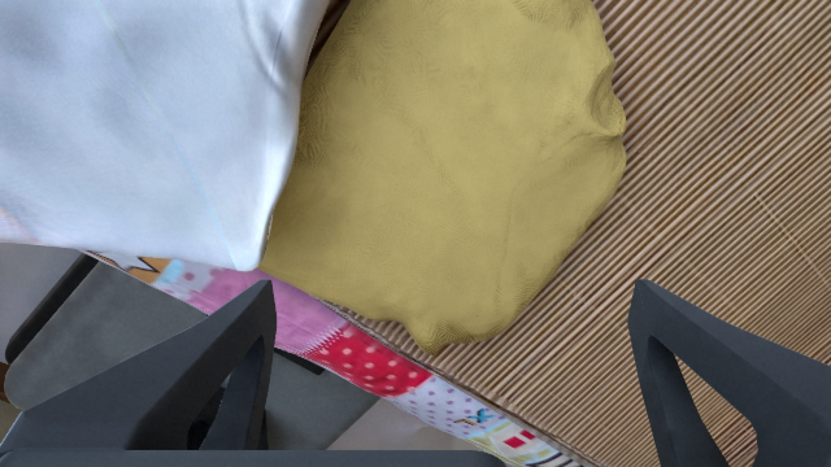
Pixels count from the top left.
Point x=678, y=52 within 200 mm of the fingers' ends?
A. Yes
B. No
B.
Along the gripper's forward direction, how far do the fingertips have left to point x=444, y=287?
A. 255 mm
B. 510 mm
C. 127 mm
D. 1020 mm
A.
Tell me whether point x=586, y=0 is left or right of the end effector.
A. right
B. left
A.
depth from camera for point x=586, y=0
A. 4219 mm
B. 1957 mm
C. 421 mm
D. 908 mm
C.
